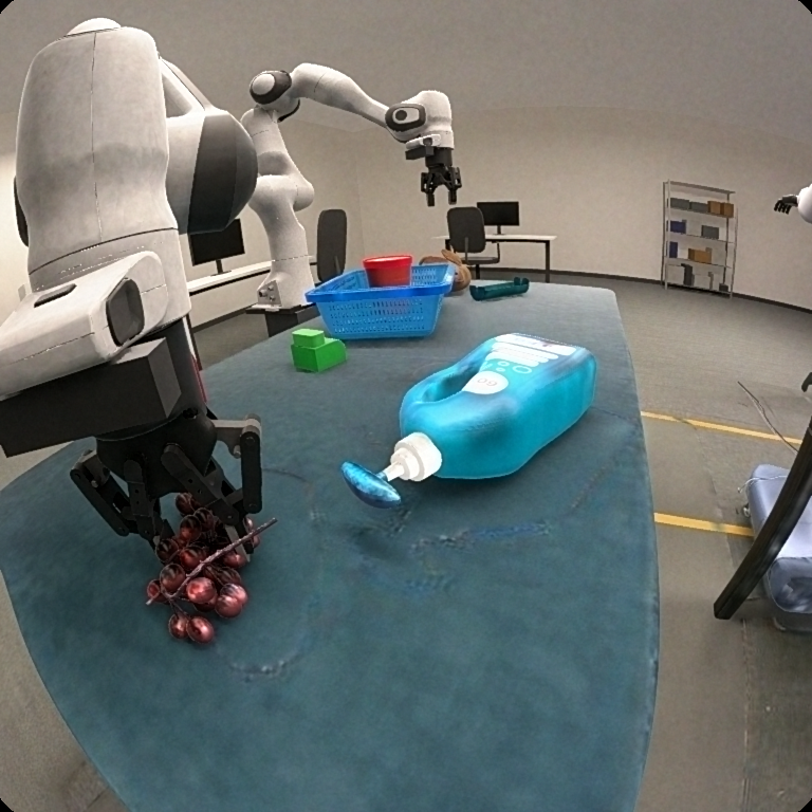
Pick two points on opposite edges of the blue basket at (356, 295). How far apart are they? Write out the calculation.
True size ≈ 22.6 cm
Endpoints: (317, 306), (442, 299)
Size in pixels = √((442 - 317)² + (306 - 299)²) = 125 px
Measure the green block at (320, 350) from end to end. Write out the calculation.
True size ≈ 8.8 cm
Endpoints: (291, 350), (345, 350)
Size in pixels = 345 - 291 = 54 px
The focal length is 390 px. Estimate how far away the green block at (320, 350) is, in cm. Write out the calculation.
Distance from the camera = focal length · true size / size in pixels = 390 · 8.8 / 54 = 63.6 cm
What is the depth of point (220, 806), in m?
0.097
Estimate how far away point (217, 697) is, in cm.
15.4
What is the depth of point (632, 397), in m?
0.429
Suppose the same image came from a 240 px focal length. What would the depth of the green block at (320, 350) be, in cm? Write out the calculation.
Distance from the camera = focal length · true size / size in pixels = 240 · 8.8 / 54 = 39.1 cm
